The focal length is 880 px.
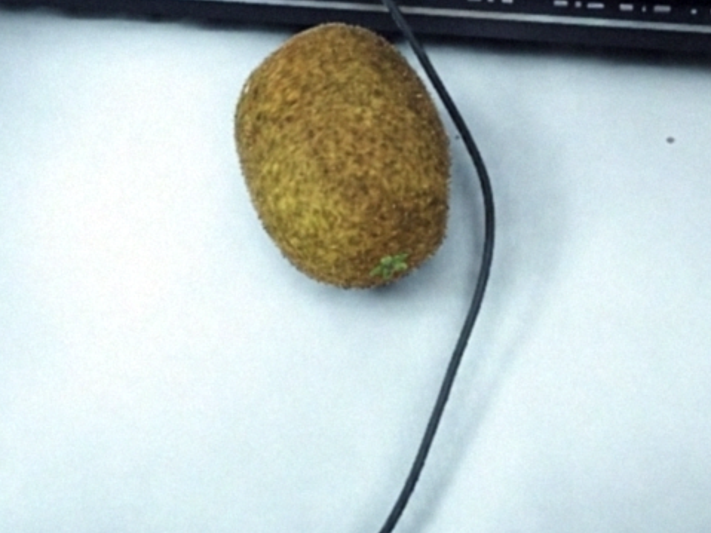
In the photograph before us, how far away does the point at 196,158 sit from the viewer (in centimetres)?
28.0

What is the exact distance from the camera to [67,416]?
0.246m

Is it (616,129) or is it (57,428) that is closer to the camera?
(57,428)

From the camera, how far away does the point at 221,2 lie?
11.18 inches

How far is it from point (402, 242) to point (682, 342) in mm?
81

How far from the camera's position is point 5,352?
0.258 m

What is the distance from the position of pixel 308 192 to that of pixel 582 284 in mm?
85

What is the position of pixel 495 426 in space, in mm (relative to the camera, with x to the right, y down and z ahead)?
(37, 42, 229)

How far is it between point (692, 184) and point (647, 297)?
3.9cm

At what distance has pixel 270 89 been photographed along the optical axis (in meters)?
0.226

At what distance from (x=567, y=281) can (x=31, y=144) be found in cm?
17.8

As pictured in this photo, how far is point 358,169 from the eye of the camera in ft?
0.682

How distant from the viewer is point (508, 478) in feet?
0.729

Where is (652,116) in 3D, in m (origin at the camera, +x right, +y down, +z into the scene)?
(0.090, -0.046, 0.265)

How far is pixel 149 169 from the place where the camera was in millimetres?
281

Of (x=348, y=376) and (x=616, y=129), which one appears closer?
(x=348, y=376)

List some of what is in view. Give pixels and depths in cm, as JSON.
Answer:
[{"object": "kiwi", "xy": [305, 164], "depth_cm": 21.1}]

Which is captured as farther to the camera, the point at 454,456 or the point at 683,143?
the point at 683,143
